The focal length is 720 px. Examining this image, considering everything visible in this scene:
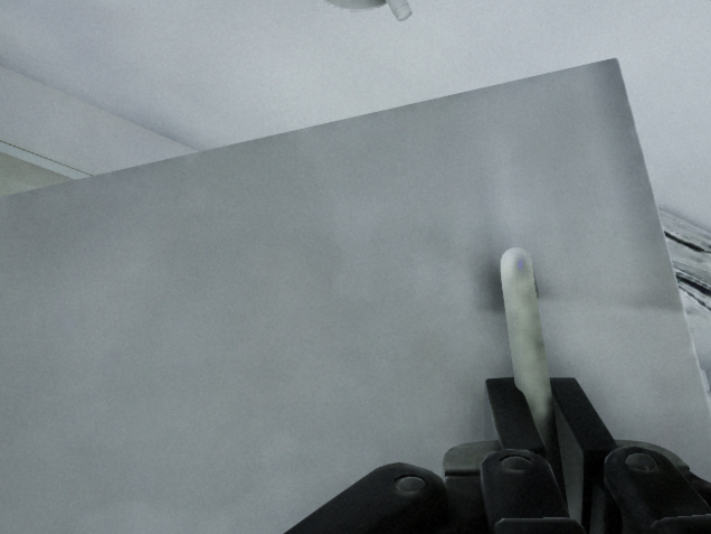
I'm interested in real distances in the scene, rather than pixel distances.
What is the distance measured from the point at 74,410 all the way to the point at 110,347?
0.02 m

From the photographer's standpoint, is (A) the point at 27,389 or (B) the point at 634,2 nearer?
(A) the point at 27,389

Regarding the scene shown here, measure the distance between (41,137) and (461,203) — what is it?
2.529 feet

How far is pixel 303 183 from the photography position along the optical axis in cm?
24.0

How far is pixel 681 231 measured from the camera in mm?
1142

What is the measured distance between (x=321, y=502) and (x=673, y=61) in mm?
849

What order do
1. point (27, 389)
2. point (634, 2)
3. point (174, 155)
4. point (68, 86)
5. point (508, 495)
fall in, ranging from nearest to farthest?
point (508, 495), point (27, 389), point (634, 2), point (68, 86), point (174, 155)

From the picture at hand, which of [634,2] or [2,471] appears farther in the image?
[634,2]

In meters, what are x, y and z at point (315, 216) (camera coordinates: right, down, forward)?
(-0.013, -0.016, 0.232)

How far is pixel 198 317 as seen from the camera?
227 millimetres

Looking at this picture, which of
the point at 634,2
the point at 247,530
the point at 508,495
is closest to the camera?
the point at 508,495

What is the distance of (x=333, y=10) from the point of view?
0.80 meters

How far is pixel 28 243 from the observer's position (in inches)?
10.51

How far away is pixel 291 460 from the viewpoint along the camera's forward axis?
19.5 cm

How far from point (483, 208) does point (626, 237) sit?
1.64 inches

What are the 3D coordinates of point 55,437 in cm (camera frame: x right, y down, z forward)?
(-9.1, 5.2, 22.2)

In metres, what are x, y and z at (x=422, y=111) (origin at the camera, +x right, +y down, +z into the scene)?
(0.022, -0.051, 0.239)

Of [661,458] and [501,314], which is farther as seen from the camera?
[501,314]

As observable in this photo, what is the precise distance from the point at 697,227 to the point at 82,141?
0.94m

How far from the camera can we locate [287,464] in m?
0.20

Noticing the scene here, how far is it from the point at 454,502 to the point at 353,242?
4.54 inches

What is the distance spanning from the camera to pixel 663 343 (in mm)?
178

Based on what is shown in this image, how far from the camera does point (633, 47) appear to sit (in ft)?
2.79
